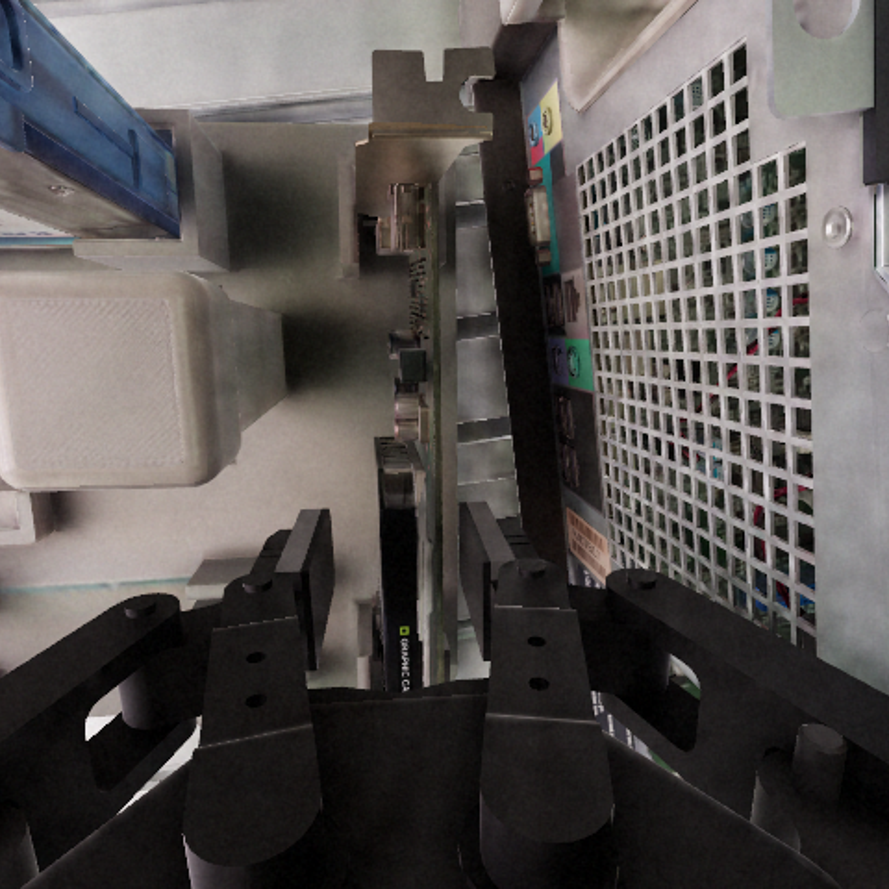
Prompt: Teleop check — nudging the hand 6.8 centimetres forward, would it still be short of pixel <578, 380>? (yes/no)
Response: no

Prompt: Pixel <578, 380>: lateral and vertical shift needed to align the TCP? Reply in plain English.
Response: To line the gripper up with pixel <578, 380>, it should move 5.7 centimetres right and 3.4 centimetres up.

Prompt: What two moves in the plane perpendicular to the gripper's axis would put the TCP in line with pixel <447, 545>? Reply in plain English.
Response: The in-plane displacement from the gripper axis to pixel <447, 545> amounts to 2.0 centimetres right and 3.4 centimetres down.

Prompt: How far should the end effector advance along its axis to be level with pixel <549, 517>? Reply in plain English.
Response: Along where the gripper points, the separation between its tips and pixel <549, 517> is 6.7 centimetres.

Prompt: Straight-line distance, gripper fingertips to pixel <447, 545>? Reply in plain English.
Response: The Euclidean distance from the gripper fingertips to pixel <447, 545> is 8.7 centimetres.

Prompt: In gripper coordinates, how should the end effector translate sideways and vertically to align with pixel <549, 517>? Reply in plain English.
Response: The alignment correction needed for pixel <549, 517> in gripper coordinates is 5.6 centimetres right and 1.9 centimetres down.

